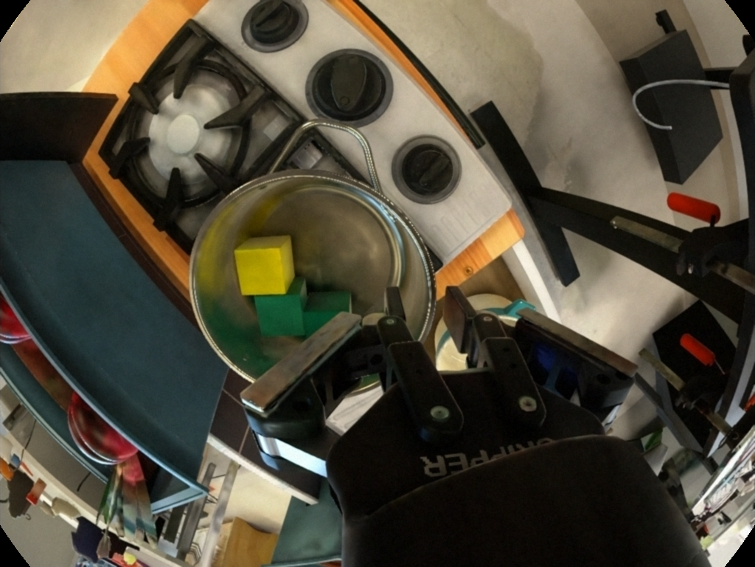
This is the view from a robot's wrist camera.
Seen from the wrist camera, the green block seen at (276, 312) is offset from the fingertips by nine centimetres left.
The in-plane displacement between the gripper axis and the surface at (276, 243) amounts to nine centimetres left and three centimetres up.
The side-to-side move that centers the gripper on the yellow cube seen at (274, 255) is eight centimetres left.
The end effector points straight at the surface at (332, 265) after shifting five centimetres left and one centimetre up.
The gripper's remaining advance to be level with the green block seen at (276, 312) is one centimetre.
Measured left/right from the fingertips, the surface at (313, 95) sits seven centimetres left.
Moving straight along its axis, the tool tip reaches the level of the surface at (332, 265) after four centimetres.
